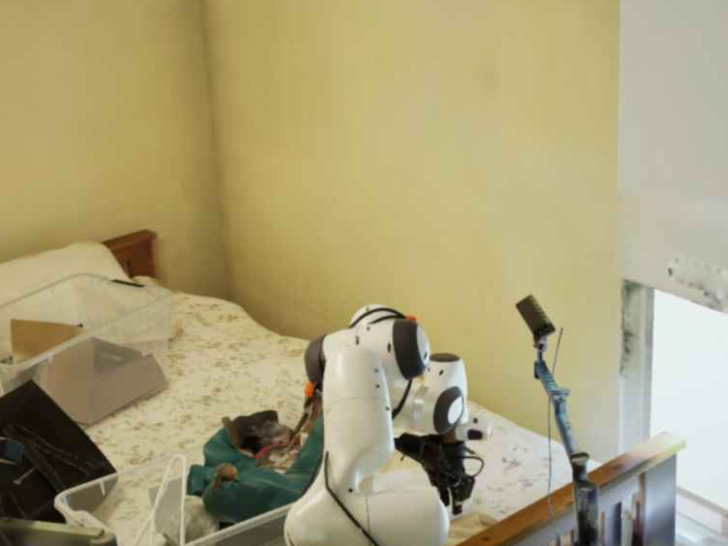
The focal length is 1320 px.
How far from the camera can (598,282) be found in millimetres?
3200

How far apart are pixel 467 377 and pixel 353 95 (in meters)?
0.876

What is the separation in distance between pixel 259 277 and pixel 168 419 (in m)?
1.176

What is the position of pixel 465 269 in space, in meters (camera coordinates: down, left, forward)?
(-0.011, -0.277, 3.608)

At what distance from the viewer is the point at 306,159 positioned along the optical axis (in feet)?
13.496

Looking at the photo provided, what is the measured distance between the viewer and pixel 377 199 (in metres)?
3.859

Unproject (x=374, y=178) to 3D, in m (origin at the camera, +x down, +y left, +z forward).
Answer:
(-0.275, -0.029, 3.847)

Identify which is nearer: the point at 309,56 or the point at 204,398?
the point at 204,398

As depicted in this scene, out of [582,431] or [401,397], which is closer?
[401,397]

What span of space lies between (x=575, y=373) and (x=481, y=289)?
377mm

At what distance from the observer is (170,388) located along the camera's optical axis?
3.611 metres

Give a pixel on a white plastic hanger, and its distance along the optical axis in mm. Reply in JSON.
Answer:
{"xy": [152, 518], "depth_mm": 2571}

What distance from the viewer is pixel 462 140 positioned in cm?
347.7

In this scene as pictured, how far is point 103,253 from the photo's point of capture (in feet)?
13.415

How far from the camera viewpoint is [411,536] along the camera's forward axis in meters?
2.020

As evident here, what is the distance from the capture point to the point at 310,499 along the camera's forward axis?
2046mm

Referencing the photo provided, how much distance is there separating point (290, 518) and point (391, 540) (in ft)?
0.525

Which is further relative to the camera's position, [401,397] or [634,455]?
[634,455]
